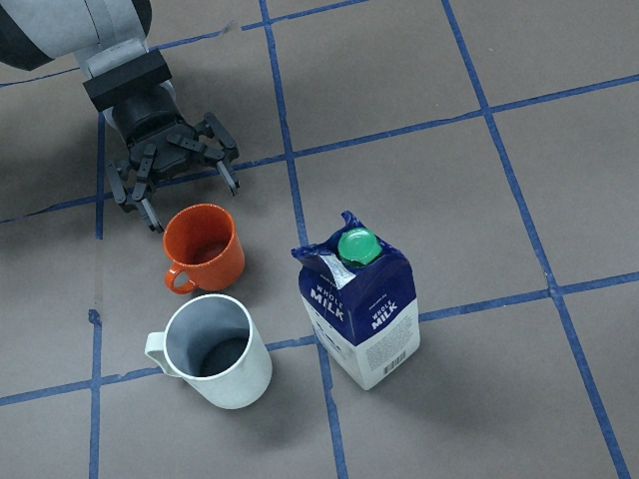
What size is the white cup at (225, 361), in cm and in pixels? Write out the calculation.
Physical size ≈ 11.9 cm
Endpoints: (175, 311), (260, 396)
Apparent size = √((260 − 175)² + (396 − 311)²) = 120 px
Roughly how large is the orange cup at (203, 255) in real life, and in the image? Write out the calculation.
Physical size ≈ 9.4 cm
Endpoints: (201, 203), (205, 290)
Apparent size = √((205 − 201)² + (290 − 203)²) = 87 px
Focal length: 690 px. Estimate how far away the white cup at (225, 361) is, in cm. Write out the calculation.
Distance = focal length × physical size / apparent size = 690 × 11.9 / 120 = 68.4 cm
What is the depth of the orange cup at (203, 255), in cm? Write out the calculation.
Distance = focal length × physical size / apparent size = 690 × 9.4 / 87 = 74.6 cm
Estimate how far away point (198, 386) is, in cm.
61.3
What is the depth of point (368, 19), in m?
0.927
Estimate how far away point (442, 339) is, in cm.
67.8
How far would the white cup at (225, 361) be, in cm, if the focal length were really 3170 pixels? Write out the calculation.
Distance = focal length × physical size / apparent size = 3170 × 11.9 / 120 = 314.4 cm
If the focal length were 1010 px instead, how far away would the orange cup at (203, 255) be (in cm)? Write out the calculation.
Distance = focal length × physical size / apparent size = 1010 × 9.4 / 87 = 109.1 cm
